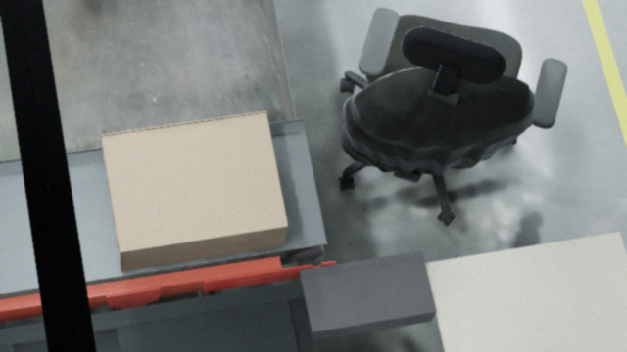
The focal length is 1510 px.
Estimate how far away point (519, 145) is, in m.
5.522
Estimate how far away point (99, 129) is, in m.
4.506
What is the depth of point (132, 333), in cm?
431.2
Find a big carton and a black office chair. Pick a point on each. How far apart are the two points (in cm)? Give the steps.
Big carton: at (204, 194), depth ~ 424.2 cm
Black office chair: at (419, 92), depth ~ 434.4 cm
Gap in the image plane ~ 68.0 cm
Depth gap = 434.4 - 424.2 = 10.2 cm
Distance = sqrt(gap in the image plane**2 + depth gap**2) = sqrt(68.0**2 + 10.2**2) = 68.8 cm
